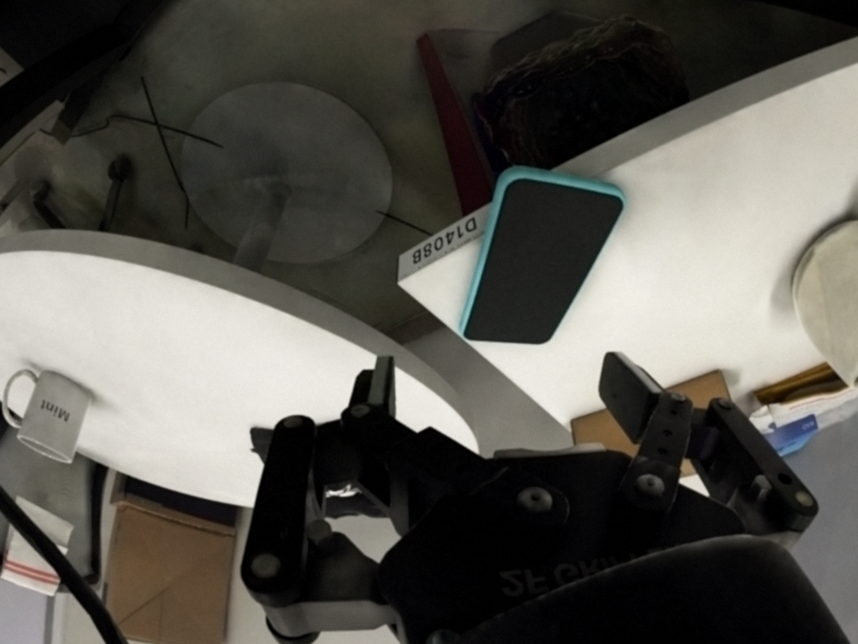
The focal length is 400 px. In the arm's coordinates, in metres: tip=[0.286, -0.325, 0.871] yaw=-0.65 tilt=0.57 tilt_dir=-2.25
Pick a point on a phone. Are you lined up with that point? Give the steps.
Phone: at (529, 285)
Where the gripper would land: (435, 13)
Gap right in the picture ≈ 0.034 m
Gap up in the picture ≈ -0.033 m
Picture right, in the arm's axes = (cos(yaw), sin(yaw)) = (cos(-0.65), sin(-0.65)) = (0.796, -0.605)
Picture up, in the arm's axes = (-sin(yaw), cos(yaw)) = (0.605, 0.796)
Move = gap right · picture right + gap up · picture up = 0.034 · (0.796, -0.605) + (-0.033) · (0.605, 0.796) = (0.007, -0.047) m
Target = tip + move = (0.286, -0.325) + (0.007, -0.047) = (0.293, -0.372) m
Distance to move = √(0.007² + (-0.047)²) = 0.048 m
Lined up (within 0.02 m)? 0.048 ≥ 0.02, so no
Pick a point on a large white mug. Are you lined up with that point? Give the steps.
Large white mug: at (841, 282)
Where the gripper would land: (435, 13)
Gap right in the picture ≈ 0.248 m
Gap up in the picture ≈ 0.035 m, ignoring height (the point only appears below the landing spot because of the viewpoint)
Picture right, in the arm's axes = (cos(yaw), sin(yaw)) = (cos(-0.65), sin(-0.65)) = (0.796, -0.605)
Picture up, in the arm's axes = (-sin(yaw), cos(yaw)) = (0.605, 0.796)
Move = gap right · picture right + gap up · picture up = 0.248 · (0.796, -0.605) + 0.035 · (0.605, 0.796) = (0.219, -0.122) m
Target = tip + move = (0.286, -0.325) + (0.219, -0.122) = (0.505, -0.447) m
Distance to move = √(0.219² + (-0.122)²) = 0.251 m
Lined up (within 0.02 m)? 0.251 ≥ 0.02, so no
